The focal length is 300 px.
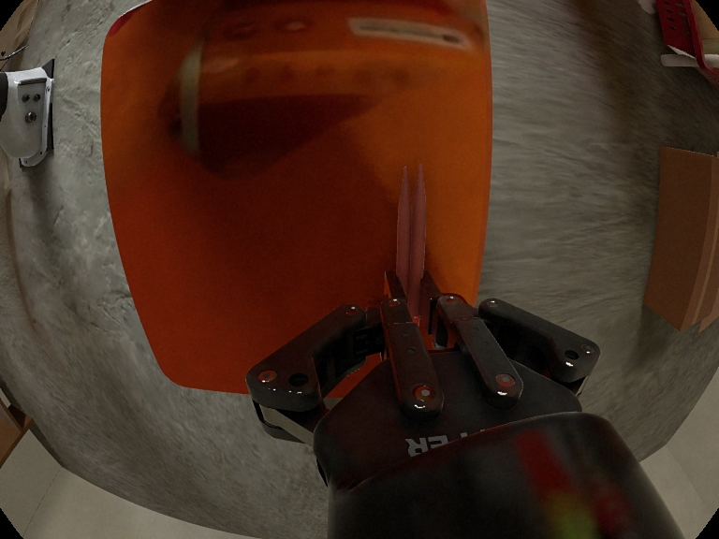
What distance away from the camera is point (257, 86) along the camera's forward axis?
139 millimetres

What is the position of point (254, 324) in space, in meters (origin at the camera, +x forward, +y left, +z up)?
(0.198, 0.074, -0.039)

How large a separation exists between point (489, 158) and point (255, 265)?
0.161 metres

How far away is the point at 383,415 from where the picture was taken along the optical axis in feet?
0.241

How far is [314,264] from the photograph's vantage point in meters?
0.181

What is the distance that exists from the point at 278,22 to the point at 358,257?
0.498ft

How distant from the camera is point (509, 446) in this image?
0.115 ft

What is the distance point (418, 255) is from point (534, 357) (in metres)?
0.077

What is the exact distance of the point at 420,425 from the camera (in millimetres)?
69

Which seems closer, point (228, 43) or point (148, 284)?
point (228, 43)

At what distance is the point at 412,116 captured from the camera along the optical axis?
0.148m

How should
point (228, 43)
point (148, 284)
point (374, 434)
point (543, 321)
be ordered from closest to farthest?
point (374, 434) < point (543, 321) < point (228, 43) < point (148, 284)

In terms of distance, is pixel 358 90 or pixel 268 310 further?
pixel 268 310

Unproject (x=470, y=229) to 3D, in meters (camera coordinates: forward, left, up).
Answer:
(0.174, -0.069, 0.025)

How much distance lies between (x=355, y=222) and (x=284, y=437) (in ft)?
0.399

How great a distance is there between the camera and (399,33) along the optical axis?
0.129m

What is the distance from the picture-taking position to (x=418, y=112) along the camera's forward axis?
14.8 centimetres

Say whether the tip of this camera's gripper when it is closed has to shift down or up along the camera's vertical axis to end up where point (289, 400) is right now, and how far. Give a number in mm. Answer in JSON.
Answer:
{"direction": "down", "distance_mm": 28}

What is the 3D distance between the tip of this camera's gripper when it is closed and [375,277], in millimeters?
21

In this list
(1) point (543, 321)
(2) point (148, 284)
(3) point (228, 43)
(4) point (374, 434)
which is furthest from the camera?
(2) point (148, 284)

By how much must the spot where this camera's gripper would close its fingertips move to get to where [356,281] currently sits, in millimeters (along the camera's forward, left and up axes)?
(13, 29, 2)

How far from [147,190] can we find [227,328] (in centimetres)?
11.4

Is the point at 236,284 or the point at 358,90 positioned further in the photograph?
the point at 236,284

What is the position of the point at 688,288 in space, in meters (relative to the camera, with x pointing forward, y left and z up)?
(0.338, -0.679, -0.040)

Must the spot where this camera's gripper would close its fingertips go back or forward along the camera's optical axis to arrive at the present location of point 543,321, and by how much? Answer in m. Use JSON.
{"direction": "back", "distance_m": 0.067}

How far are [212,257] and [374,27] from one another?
17.2 cm

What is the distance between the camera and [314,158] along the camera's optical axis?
157 millimetres
